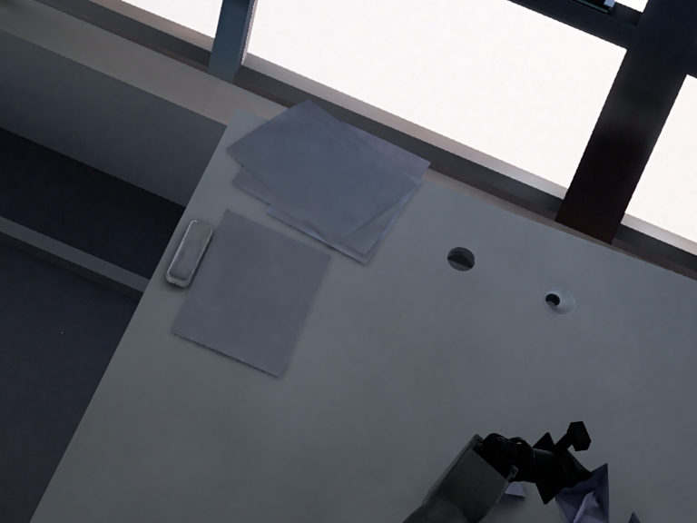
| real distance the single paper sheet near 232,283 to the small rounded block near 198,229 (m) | 0.12 |
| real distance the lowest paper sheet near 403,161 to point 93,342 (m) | 0.89 |
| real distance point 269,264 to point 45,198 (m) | 1.02 |
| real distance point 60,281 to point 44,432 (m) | 0.37 |
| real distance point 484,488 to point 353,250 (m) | 0.69 |
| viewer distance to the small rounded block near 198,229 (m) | 4.36 |
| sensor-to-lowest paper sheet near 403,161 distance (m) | 4.55 |
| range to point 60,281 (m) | 5.13 |
